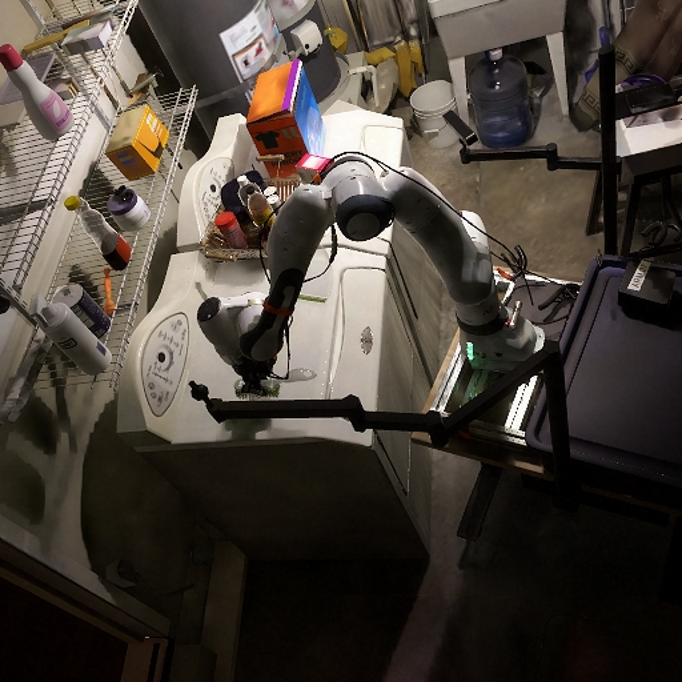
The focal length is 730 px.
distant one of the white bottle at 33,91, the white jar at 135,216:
the white jar
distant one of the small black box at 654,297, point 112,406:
point 112,406
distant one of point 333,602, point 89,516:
point 333,602
